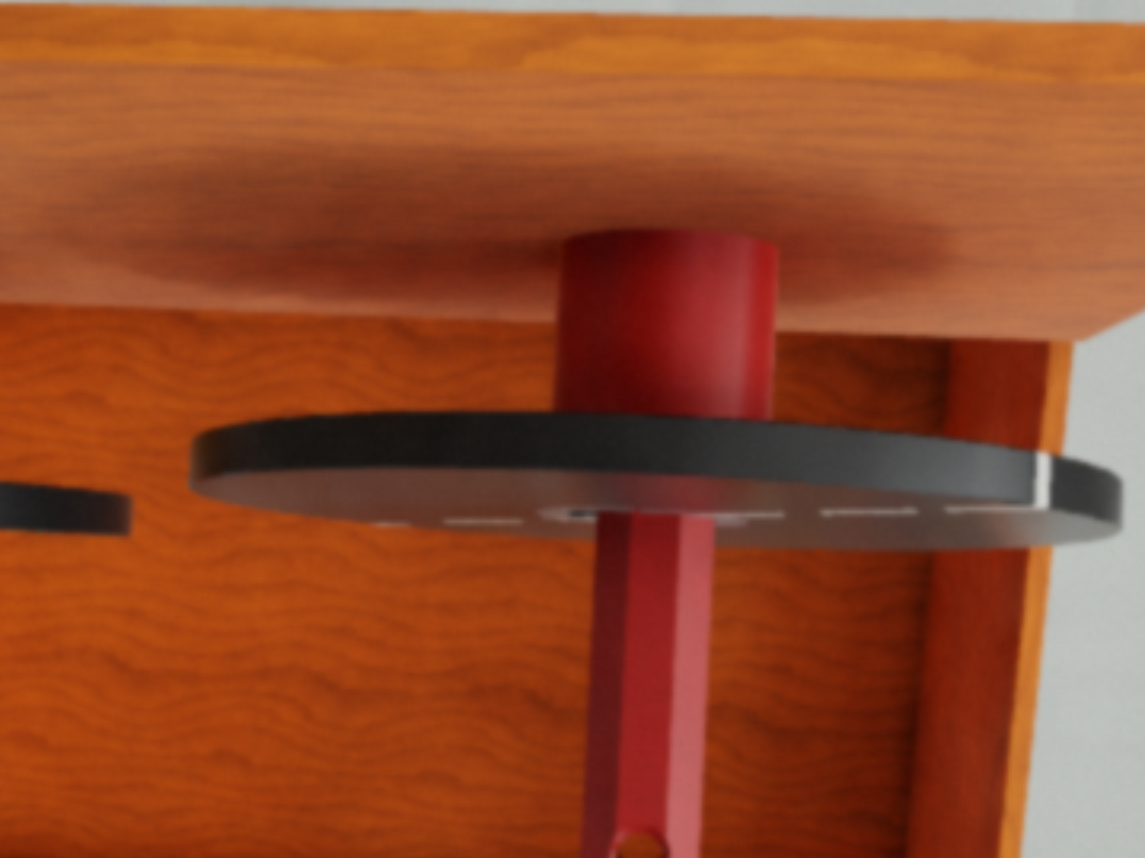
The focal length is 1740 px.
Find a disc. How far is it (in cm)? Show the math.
Location: (518, 495)
Opposite edges: (188, 456), (1122, 501)
Size in pixels = √((1122 − 188)² + (501 − 456)²) = 935 px
True size ≈ 12.5 cm
Depth = focal length × true size ÷ size in pixels = 1740 × 12.5 ÷ 935 = 23.3 cm
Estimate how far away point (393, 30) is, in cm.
17.8
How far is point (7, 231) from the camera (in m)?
0.285
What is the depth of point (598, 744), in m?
0.265
